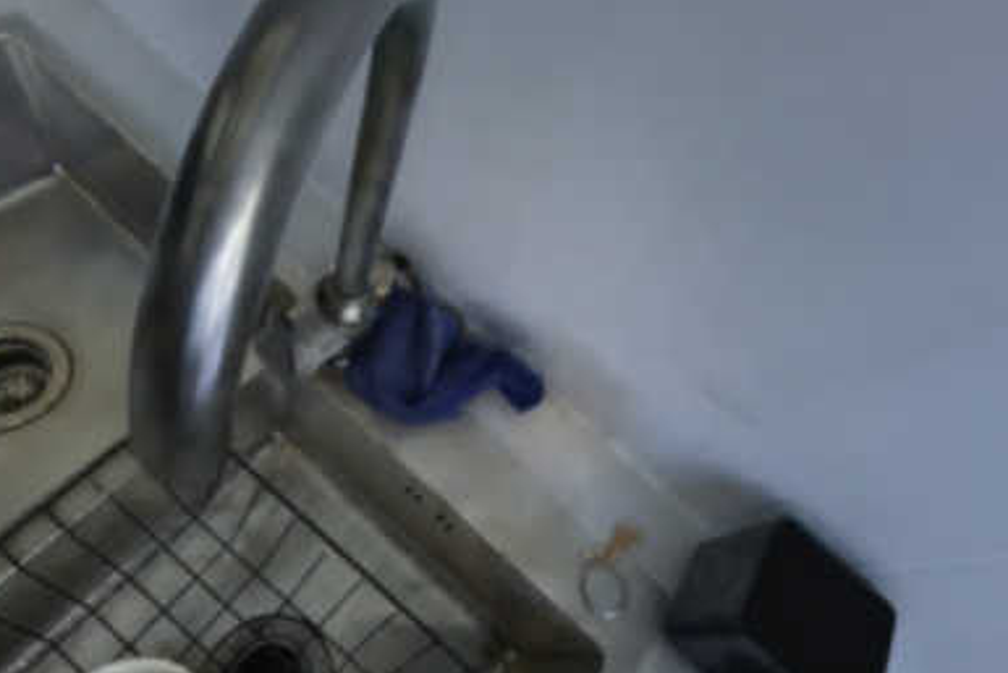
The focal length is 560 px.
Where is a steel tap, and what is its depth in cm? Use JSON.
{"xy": [331, 302], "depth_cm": 38.7}
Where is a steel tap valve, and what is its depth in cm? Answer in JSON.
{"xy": [305, 346], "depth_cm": 38.3}
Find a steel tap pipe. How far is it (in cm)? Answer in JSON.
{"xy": [176, 386], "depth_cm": 11.7}
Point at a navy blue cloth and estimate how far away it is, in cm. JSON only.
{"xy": [388, 362], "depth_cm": 41.0}
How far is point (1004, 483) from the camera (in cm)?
30.5
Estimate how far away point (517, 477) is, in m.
0.455
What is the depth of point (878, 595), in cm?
39.2
